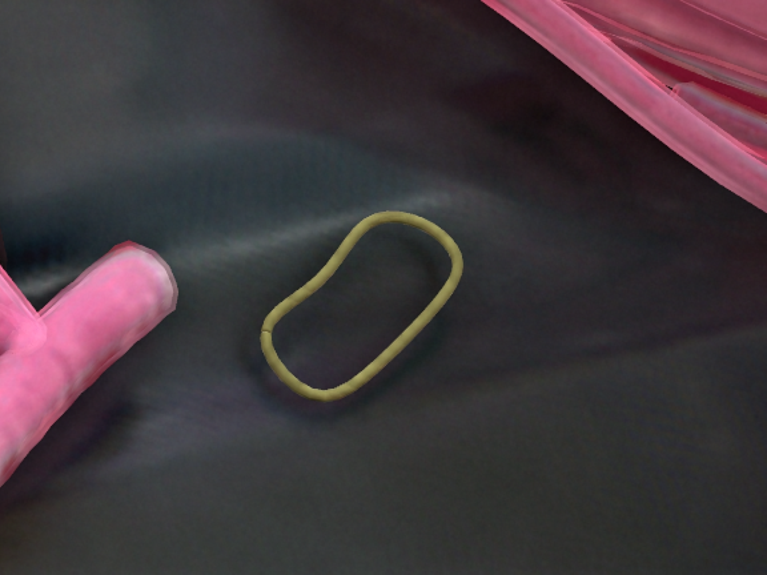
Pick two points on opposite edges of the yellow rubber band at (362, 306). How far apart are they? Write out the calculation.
True size ≈ 1.8 cm
Edge pixels: (323, 267), (404, 347)
Size in pixels = √((404 − 323)² + (347 − 267)²) = 114 px
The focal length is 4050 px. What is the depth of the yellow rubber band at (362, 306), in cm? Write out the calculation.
Depth = focal length × true size ÷ size in pixels = 4050 × 1.8 ÷ 114 = 63.9 cm
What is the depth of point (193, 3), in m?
0.635
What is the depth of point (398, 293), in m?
0.615
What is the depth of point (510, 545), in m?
0.590
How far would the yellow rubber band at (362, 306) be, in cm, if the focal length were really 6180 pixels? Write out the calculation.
Depth = focal length × true size ÷ size in pixels = 6180 × 1.8 ÷ 114 = 97.6 cm
